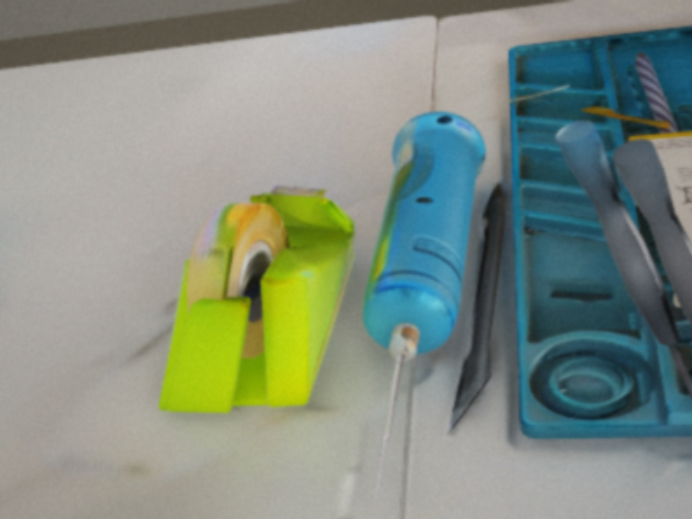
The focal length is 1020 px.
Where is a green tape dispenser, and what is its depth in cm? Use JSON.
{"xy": [280, 285], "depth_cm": 34.9}
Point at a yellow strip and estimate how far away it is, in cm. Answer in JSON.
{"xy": [591, 110], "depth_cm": 48.6}
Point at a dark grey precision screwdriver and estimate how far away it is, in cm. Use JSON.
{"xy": [675, 250], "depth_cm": 27.0}
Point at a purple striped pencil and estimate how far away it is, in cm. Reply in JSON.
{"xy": [652, 86], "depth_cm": 48.8}
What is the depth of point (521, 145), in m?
0.48
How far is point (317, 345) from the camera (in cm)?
37.3
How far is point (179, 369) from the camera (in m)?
0.37
